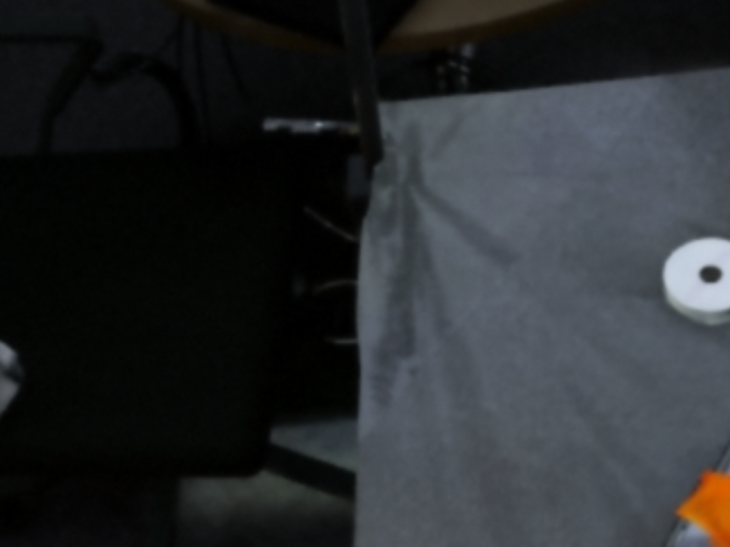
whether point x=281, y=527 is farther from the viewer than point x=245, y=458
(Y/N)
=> Y
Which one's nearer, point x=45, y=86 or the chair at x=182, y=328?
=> the chair at x=182, y=328
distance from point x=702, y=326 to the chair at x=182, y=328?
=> 68 cm
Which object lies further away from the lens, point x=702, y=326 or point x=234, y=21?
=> point x=234, y=21
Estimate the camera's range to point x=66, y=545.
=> 213 cm
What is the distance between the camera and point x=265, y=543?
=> 208 cm
